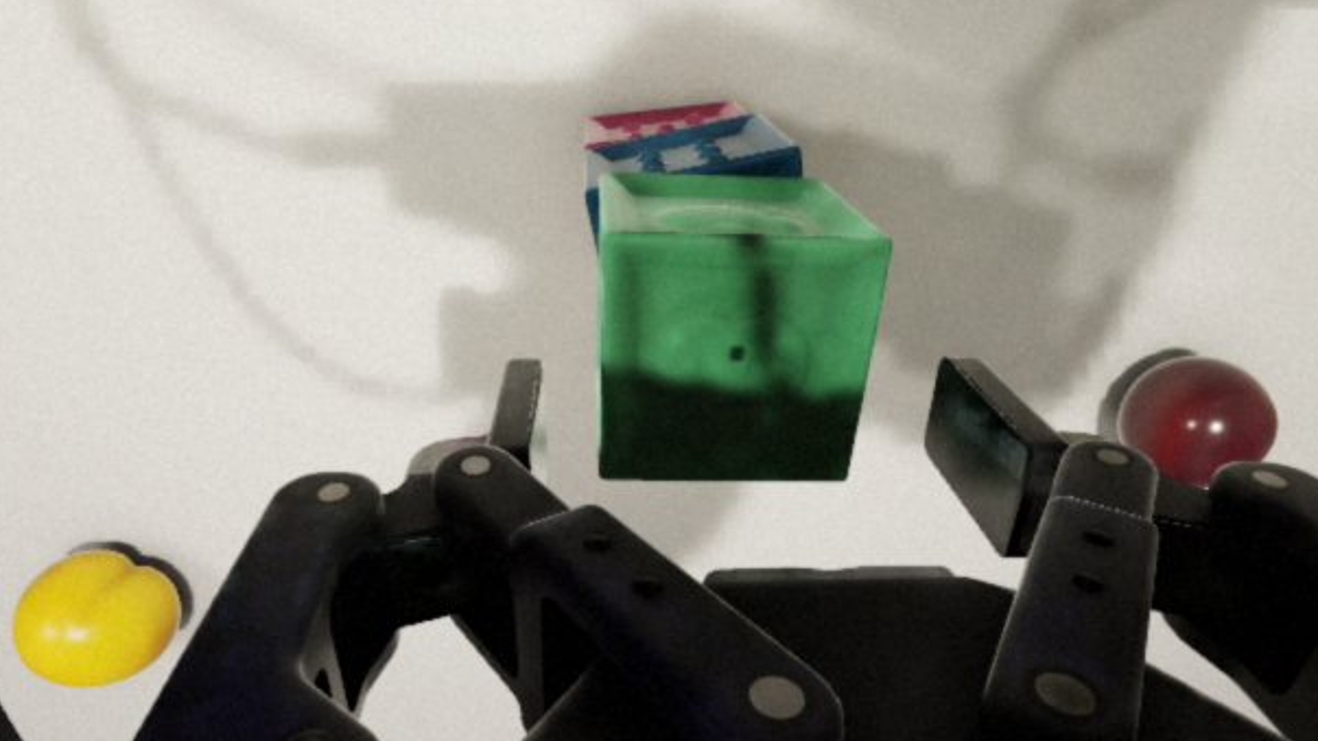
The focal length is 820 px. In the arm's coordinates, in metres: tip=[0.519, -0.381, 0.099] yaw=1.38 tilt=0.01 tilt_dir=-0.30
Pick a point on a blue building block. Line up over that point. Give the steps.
Blue building block: pixel (768, 147)
Going straight down, the gripper lands at: (701, 299)
Offset right in the picture ≈ 0.017 m
Offset up in the picture ≈ 0.036 m
Picture right, in the arm's axes = (cos(yaw), sin(yaw)) = (cos(1.38), sin(1.38)) = (0.190, 0.982)
Picture up, in the arm's axes = (-sin(yaw), cos(yaw)) = (-0.982, 0.190)
Move = offset right × picture right + offset up × picture up = 0.017 × (0.190, 0.982) + 0.036 × (-0.982, 0.190) = (-0.032, 0.024) m
Goal = tip + move = (0.519, -0.381) + (-0.032, 0.024) = (0.487, -0.357) m
Length of the move = √((-0.032)² + 0.024²) = 0.040 m
Lined up before moving (within 0.02 m)? 0.040 ≥ 0.02, so no
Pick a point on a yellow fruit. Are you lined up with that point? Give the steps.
Yellow fruit: pixel (108, 597)
Going straight down, the gripper lands at: (701, 299)
Offset right in the picture ≈ -0.232 m
Offset up in the picture ≈ -0.159 m
Picture right, in the arm's axes = (cos(yaw), sin(yaw)) = (cos(1.38), sin(1.38)) = (0.190, 0.982)
Picture up, in the arm's axes = (-sin(yaw), cos(yaw)) = (-0.982, 0.190)
Move = offset right × picture right + offset up × picture up = -0.232 × (0.190, 0.982) + (-0.159) × (-0.982, 0.190) = (0.112, -0.258) m
Goal = tip + move = (0.519, -0.381) + (0.112, -0.258) = (0.631, -0.639) m
Length of the move = √(0.112² + (-0.258)²) = 0.281 m
Lined up (within 0.02 m)? 0.281 ≥ 0.02, so no
